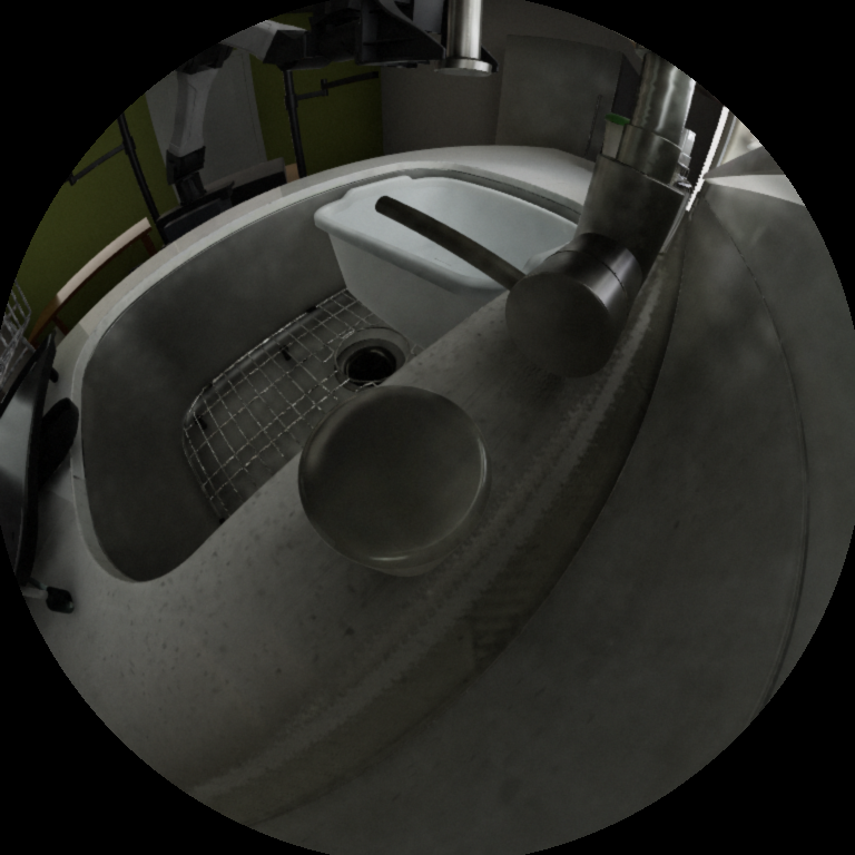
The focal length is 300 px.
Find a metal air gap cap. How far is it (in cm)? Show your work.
Pixel: (418, 475)
Edges: (327, 545), (463, 409)
Size in pixels = sqrt((463 - 327)^2 + (545 - 409)^2) = 192 px
Real size: about 4.1 cm
Distance from the camera = focal length * real size / size in pixels = 300 * 4.1 / 192 = 6.4 cm
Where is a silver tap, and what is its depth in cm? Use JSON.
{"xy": [632, 231], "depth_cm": 9.5}
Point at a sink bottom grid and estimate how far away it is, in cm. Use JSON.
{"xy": [312, 308], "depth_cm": 50.9}
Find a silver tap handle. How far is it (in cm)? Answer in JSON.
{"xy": [559, 302], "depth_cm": 9.0}
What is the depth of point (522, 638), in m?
0.092
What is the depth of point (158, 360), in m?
0.328
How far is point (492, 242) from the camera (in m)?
0.503
